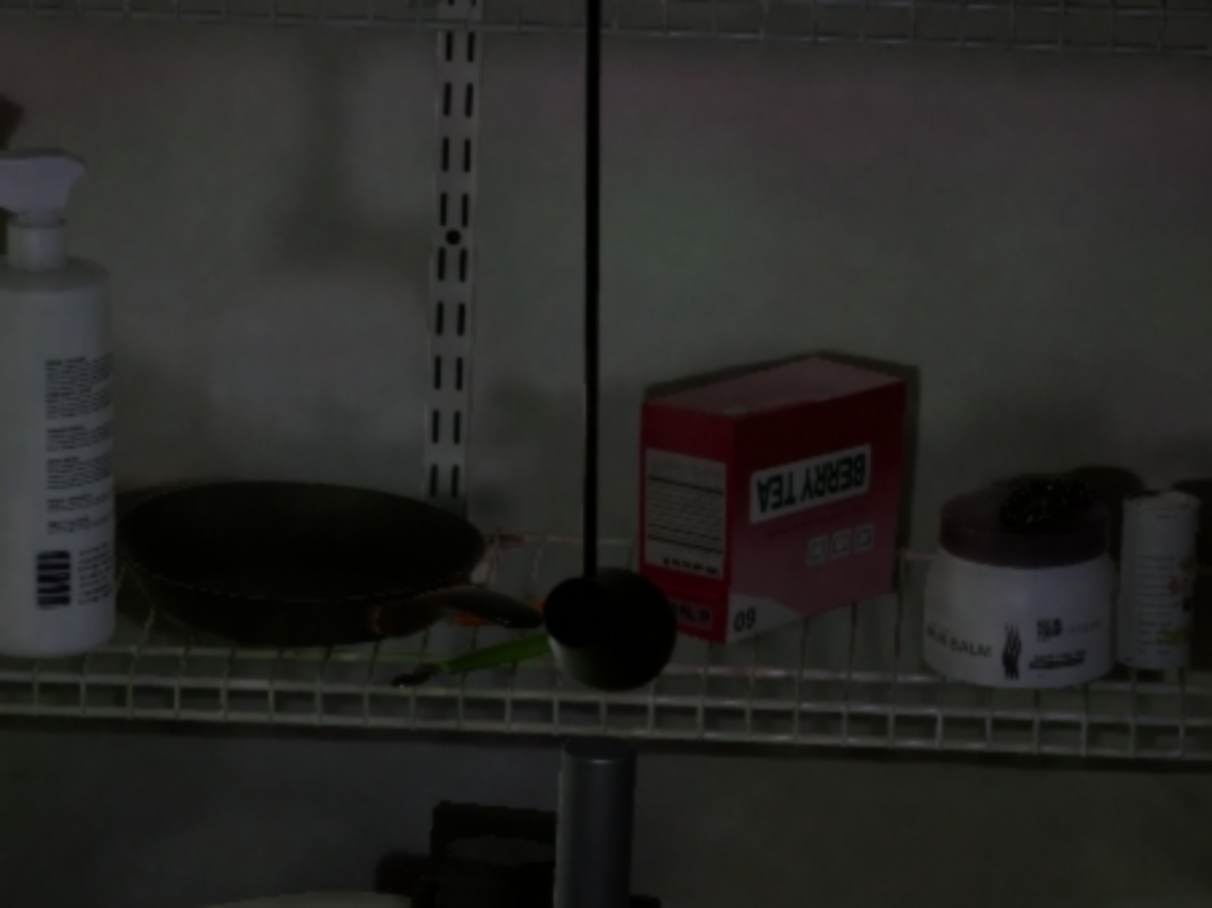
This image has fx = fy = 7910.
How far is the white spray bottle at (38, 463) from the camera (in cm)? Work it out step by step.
Physical size ≈ 24.2 cm
Edge pixels: (36, 210), (41, 658)
Size in pixels = √((41 − 36)² + (658 − 210)²) = 448 px
Distance from the camera = focal length × physical size / size in pixels = 7910 × 24.2 / 448 = 427.3 cm
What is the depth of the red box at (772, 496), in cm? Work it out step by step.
Physical size ≈ 14.6 cm
Edge pixels: (772, 368), (772, 627)
Size in pixels = 627 − 368 = 259 px
Distance from the camera = focal length × physical size / size in pixels = 7910 × 14.6 / 259 = 445.9 cm
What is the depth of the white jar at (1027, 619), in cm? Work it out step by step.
Physical size ≈ 10.2 cm
Edge pixels: (924, 618), (1117, 621)
Size in pixels = √((1117 − 924)² + (621 − 618)²) = 193 px
Distance from the camera = focal length × physical size / size in pixels = 7910 × 10.2 / 193 = 418.0 cm
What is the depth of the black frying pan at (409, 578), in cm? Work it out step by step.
Physical size ≈ 19.9 cm
Edge pixels: (126, 564), (474, 564)
Size in pixels = 474 − 126 = 348 px
Distance from the camera = focal length × physical size / size in pixels = 7910 × 19.9 / 348 = 452.3 cm
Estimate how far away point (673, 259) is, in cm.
446.6
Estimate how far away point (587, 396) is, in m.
2.624
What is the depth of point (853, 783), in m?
4.545
